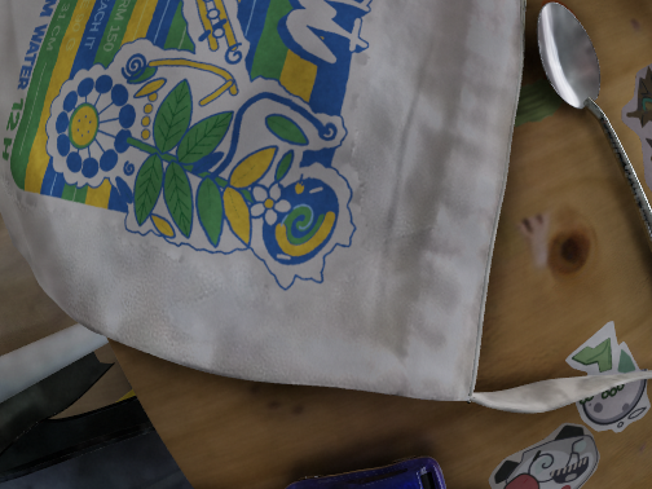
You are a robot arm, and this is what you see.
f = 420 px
What's the distance to the white tote bag near <162, 118> from the camera position? Report lengths in centimeters. A rough figure will do. Answer in JSON. Answer: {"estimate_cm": 16}
Estimate the camera's range to the silver spoon near <580, 69>. Report lengths in centimeters. A rough figure will do. Answer in JSON. Answer: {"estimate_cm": 15}
what is distance between the silver spoon near <580, 69> and the white tote bag near <162, 118>
Report lengths in centimeters. A rough figure will do. Answer in JSON. Answer: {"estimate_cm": 18}
For the point at <87, 124> and the point at <86, 379>, whose distance to the camera is larger? Answer in JSON. Answer: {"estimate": "point at <86, 379>"}
Where along the depth axis is the point at <189, 432>, counting from the camera? Report lengths in centimeters. A rough figure will do. Answer in JSON. Answer: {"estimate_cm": 17}
Check whether the distance from the camera to the point at <211, 201> is below 10 cm. Answer in JSON. Answer: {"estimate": false}
what is distance of the point at <225, 16> to the camera
Report lengths in centimeters. A rough figure will do. Answer in JSON. Answer: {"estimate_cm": 16}
Let me check the distance from the point at <555, 245> to the point at <211, 201>. Report lengths in centimeters. A rough figure will do. Answer in JSON. Answer: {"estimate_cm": 14}
